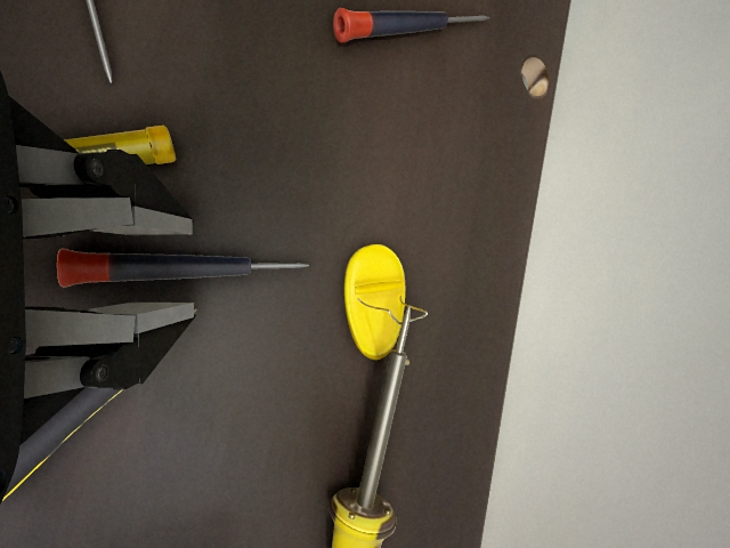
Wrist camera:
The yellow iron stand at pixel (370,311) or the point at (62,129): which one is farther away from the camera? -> The yellow iron stand at pixel (370,311)
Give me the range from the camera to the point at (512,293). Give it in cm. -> 28.5 centimeters
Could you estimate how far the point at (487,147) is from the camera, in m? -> 0.271 meters
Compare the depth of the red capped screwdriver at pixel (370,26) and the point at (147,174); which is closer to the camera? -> The point at (147,174)
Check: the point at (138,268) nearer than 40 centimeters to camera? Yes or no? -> Yes
